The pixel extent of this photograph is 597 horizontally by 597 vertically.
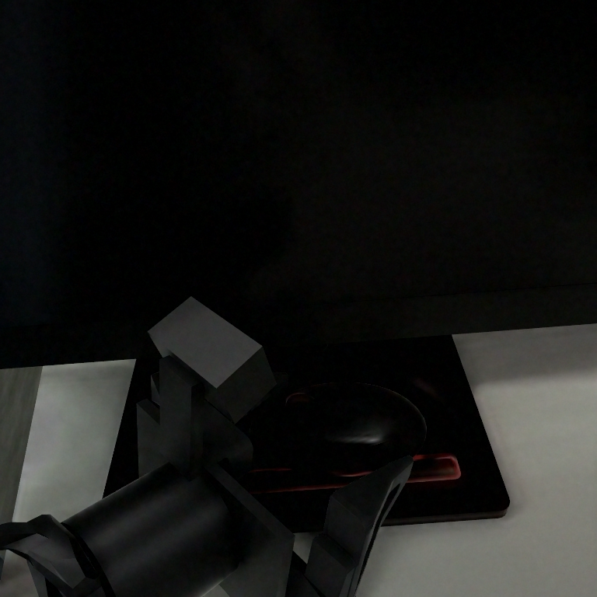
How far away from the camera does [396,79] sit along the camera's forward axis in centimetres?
21.7

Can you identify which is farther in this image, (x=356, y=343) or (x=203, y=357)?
(x=356, y=343)

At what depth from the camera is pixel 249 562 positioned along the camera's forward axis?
239 mm

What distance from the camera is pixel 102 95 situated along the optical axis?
0.707ft

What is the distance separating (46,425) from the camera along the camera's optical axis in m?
0.385

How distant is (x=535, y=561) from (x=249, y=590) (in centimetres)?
15.2

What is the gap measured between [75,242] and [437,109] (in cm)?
15.8

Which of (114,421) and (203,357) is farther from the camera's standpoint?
(114,421)

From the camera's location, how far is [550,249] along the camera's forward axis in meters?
0.249

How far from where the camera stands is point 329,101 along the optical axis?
21.9 centimetres

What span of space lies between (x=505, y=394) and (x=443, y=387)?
0.140 ft

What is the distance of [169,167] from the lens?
8.97 inches

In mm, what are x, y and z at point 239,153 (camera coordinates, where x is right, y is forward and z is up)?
(-23, 227, 58)

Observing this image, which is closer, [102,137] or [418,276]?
[102,137]

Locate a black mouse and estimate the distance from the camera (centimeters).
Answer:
[385,417], 32.7 centimeters

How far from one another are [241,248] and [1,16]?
0.397ft

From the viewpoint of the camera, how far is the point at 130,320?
0.256 m

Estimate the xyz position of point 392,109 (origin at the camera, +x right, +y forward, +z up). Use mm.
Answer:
(37, 222, 74)
